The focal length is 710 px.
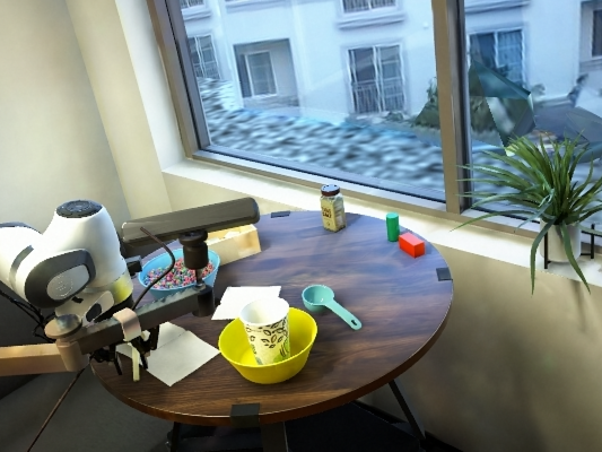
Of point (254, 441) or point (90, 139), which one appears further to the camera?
point (90, 139)

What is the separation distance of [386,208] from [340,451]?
858 millimetres

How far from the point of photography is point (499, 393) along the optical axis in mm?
2107

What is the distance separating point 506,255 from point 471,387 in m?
0.50

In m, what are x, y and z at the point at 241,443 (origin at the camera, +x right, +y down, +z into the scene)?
(-0.143, 0.521, 1.709)

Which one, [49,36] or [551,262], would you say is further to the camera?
[49,36]

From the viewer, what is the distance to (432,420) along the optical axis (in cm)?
238.3

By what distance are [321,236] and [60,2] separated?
1.70m

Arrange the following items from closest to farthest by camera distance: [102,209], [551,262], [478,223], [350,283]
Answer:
[102,209], [350,283], [551,262], [478,223]

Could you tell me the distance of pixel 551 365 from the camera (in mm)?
1923

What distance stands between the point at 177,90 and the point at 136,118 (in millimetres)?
201

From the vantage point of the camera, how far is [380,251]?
1.61 m

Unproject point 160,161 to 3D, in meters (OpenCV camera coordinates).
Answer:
(-0.558, -0.259, 2.845)

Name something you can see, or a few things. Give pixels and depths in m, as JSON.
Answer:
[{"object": "potted plant", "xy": [551, 202], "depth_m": 1.725}, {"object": "teal measuring scoop", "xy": [323, 302], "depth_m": 1.439}, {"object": "spice jar", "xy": [338, 223], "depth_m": 1.709}, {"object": "white patterned paper cup", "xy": [271, 314], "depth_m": 1.278}]

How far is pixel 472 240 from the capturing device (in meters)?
2.00

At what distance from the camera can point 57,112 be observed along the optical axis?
9.358ft

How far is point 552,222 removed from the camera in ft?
5.63

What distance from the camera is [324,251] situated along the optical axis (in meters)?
1.64
